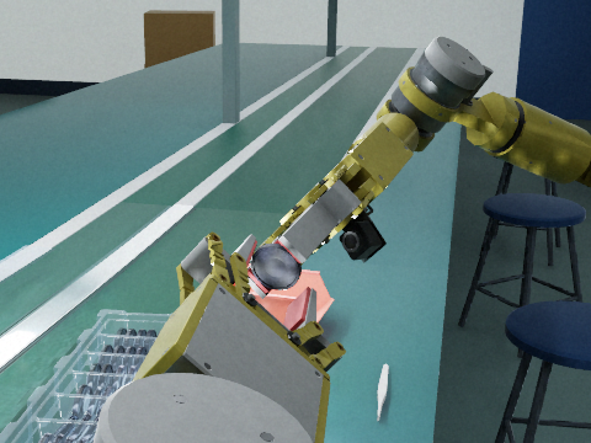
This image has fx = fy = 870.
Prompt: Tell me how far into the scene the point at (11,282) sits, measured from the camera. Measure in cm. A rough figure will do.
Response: approximately 127 cm

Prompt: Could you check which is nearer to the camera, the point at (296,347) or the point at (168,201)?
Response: the point at (296,347)

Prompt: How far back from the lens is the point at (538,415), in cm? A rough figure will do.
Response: approximately 186 cm

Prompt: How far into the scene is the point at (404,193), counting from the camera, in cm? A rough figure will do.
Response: approximately 180 cm

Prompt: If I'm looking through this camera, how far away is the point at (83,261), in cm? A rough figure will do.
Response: approximately 137 cm

